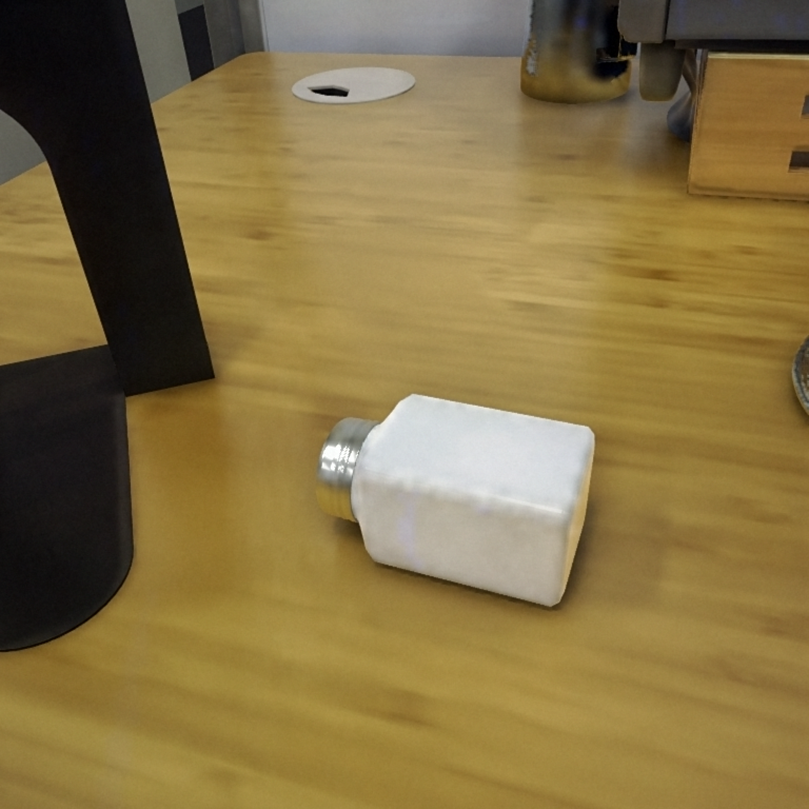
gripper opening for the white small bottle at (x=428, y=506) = 5.8 centimeters.
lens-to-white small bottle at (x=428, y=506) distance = 19.4 centimeters.
